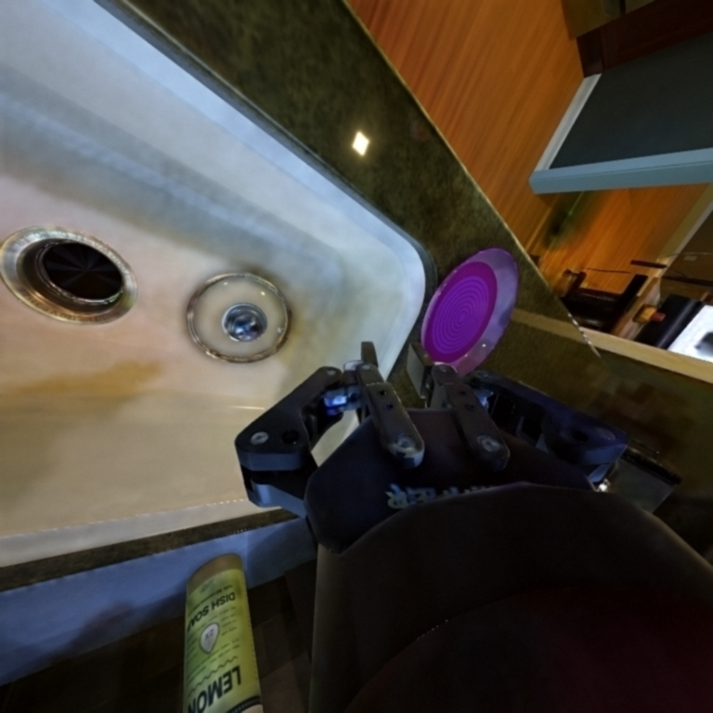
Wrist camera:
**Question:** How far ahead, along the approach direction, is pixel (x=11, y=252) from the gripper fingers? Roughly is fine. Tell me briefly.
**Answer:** About 0.16 metres.

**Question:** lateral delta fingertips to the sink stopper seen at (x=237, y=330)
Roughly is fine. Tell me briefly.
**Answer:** 0.19 metres left to line up with the sink stopper.

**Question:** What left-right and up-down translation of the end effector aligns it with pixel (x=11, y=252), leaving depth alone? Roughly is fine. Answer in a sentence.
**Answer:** Move 0.40 metres left and 0.06 metres up to align with pixel (x=11, y=252).

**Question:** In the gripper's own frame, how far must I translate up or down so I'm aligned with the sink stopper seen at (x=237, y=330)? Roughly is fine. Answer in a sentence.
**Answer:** For the arm to point straight at the sink stopper seen at (x=237, y=330), its up/down shift in the gripper's own frame is 0.05 metres down.

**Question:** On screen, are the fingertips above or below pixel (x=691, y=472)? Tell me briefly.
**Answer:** The fingertips appear above pixel (x=691, y=472) in the 2D image.

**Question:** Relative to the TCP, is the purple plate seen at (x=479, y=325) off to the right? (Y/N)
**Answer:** Y

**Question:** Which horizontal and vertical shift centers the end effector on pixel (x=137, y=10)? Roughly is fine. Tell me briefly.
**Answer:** About 0.13 metres left and 0.17 metres up.

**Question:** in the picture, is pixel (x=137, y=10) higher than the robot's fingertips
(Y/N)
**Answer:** Y.

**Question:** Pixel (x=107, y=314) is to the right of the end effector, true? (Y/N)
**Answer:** N

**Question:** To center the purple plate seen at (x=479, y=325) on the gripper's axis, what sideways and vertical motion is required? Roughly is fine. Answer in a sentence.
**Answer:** To center the purple plate seen at (x=479, y=325) on the tool axis, the gripper moves 0.18 metres right and 0.05 metres down.

